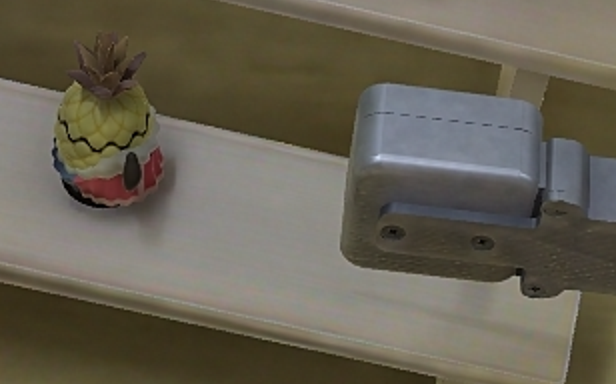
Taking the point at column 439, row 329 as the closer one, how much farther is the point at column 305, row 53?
My estimate is 140 millimetres.

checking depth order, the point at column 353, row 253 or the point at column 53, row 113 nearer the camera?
Looks like the point at column 353, row 253.

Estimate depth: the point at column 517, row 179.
Maybe 482 millimetres.

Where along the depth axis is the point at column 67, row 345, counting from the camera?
Maybe 680 millimetres.

